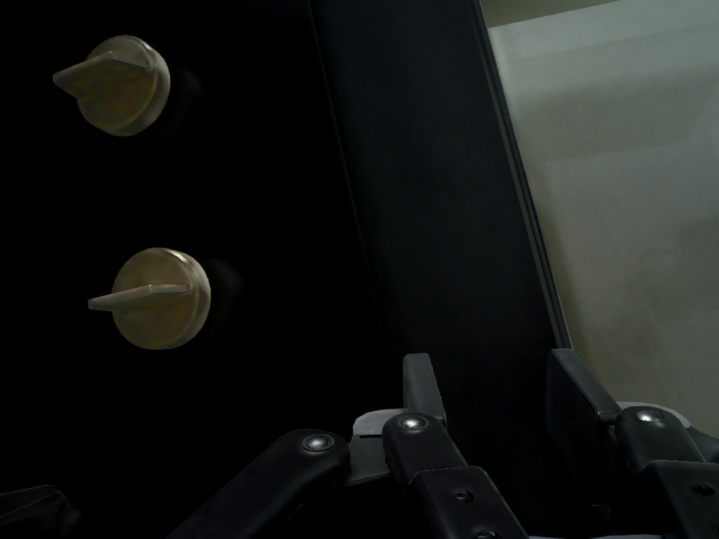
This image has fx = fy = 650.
### Compute the depth of the knob seen at (168, 317) in camera coordinates. (Unit: cm) Just the number.
25

### At what distance from the camera does the surface at (181, 530) appear? (Unit: cm) Just the number.
9

### Figure out whether the surface at (588, 422) or the surface at (163, 267) is nearer the camera.
surface at (588, 422)

### Between the knob seen at (168, 317) and the surface at (282, 274), what's the distance? (Unit: cm) Just the number.
5

### Which is farther away in this picture, the surface at (463, 461) or the surface at (282, 274)?
surface at (282, 274)

### Find the depth of the surface at (281, 397). (Unit: cm) Just the number.
25

### Determine the distance from the surface at (618, 512) to the surface at (588, 422). (Unit: cm) Just the number.
2

### What's the depth to the surface at (618, 512)? (Unit: cm) Just the number.
13

